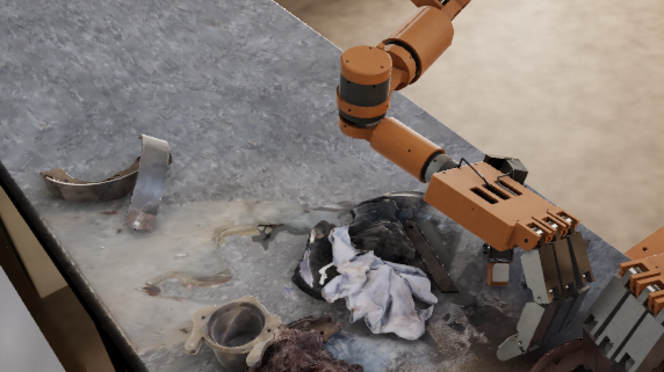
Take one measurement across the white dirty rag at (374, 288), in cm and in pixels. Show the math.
Actual size ≈ 14.8 cm
Edges: (333, 261), (424, 321)
Size in pixels = √((424 − 333)² + (321 − 261)²) = 109 px
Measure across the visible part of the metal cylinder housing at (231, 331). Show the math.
Actual size ≈ 8.9 cm
Edges: (220, 362), (244, 296)
Size in pixels = √((244 − 220)² + (362 − 296)²) = 70 px
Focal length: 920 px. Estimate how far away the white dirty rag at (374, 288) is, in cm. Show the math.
Depth = focal length × actual size ÷ size in pixels = 920 × 14.8 ÷ 109 = 124.9 cm
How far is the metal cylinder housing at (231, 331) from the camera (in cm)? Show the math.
Depth = focal length × actual size ÷ size in pixels = 920 × 8.9 ÷ 70 = 117.0 cm
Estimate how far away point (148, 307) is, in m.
1.269
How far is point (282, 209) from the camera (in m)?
1.397
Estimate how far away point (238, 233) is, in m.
1.365
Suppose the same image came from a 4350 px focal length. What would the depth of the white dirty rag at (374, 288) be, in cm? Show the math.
Depth = focal length × actual size ÷ size in pixels = 4350 × 14.8 ÷ 109 = 590.6 cm
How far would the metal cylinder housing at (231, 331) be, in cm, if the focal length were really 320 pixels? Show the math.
Depth = focal length × actual size ÷ size in pixels = 320 × 8.9 ÷ 70 = 40.7 cm
